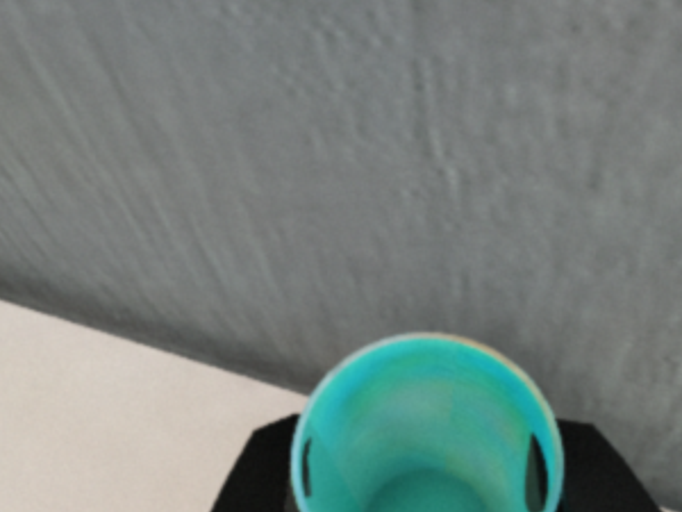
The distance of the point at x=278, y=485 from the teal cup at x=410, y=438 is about 4.0 cm.
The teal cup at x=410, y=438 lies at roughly 13.8 cm from the camera.
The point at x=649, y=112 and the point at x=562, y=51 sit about 1.4 cm from each other.
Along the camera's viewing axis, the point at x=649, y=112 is 8.8 cm out.
